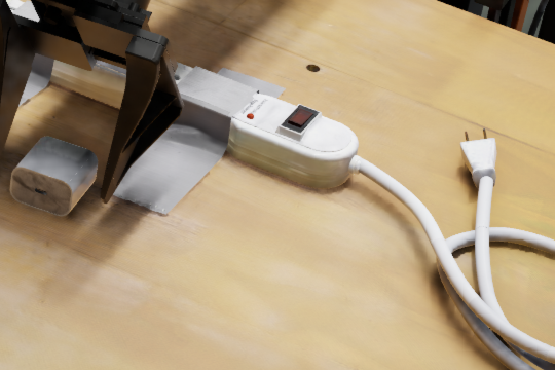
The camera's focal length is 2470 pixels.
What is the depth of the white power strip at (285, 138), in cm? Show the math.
Actual size ≈ 9.0 cm
Edges: (231, 117), (359, 167)
Apparent size = √((359 - 231)² + (167 - 117)²) = 137 px
Distance = focal length × actual size / apparent size = 2470 × 9.0 / 137 = 162.3 cm
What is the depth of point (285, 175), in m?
1.62
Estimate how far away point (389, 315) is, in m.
1.52
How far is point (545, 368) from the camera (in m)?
1.48
